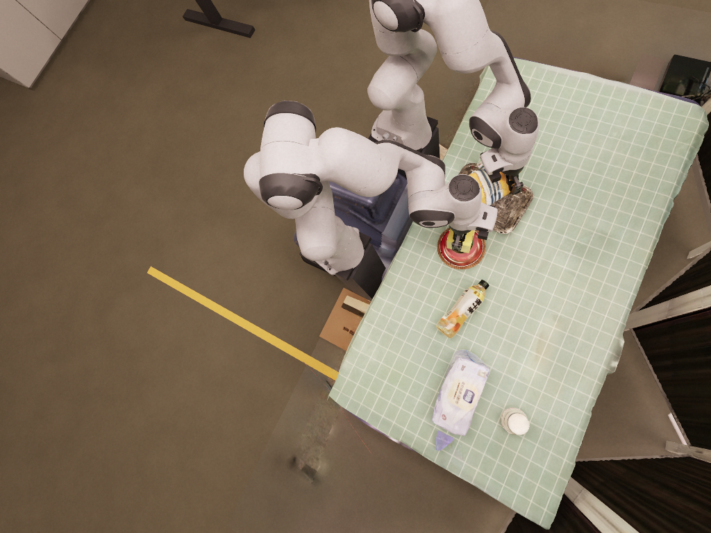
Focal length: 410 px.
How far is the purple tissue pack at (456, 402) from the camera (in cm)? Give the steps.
Real size ≈ 23.9 cm
Endpoints: (447, 430), (474, 353)
Size in pixels = √((474 − 447)² + (430 − 353)²) = 82 px
Distance = focal length × real size ÷ size in pixels = 410 × 23.9 ÷ 82 = 119.5 cm
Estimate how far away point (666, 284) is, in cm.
168.6
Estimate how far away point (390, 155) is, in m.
0.867
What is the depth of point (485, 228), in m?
1.075
